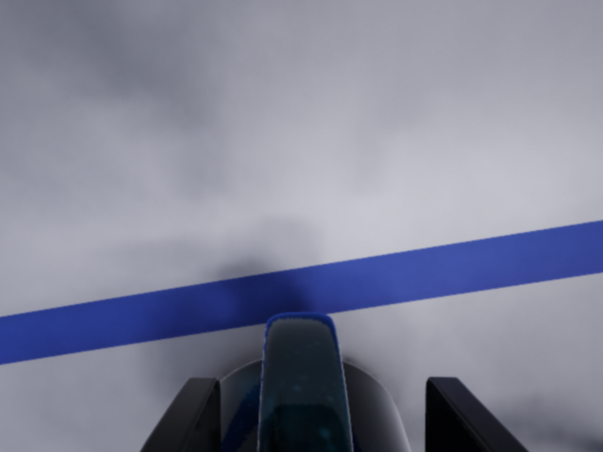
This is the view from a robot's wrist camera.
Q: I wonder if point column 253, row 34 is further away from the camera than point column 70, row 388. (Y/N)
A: N
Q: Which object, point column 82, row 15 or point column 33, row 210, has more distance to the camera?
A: point column 33, row 210
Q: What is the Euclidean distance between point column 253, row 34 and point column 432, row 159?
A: roughly 0.075 m
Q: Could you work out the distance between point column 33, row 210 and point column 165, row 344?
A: roughly 0.075 m
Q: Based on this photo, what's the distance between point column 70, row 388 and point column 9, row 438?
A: roughly 0.048 m
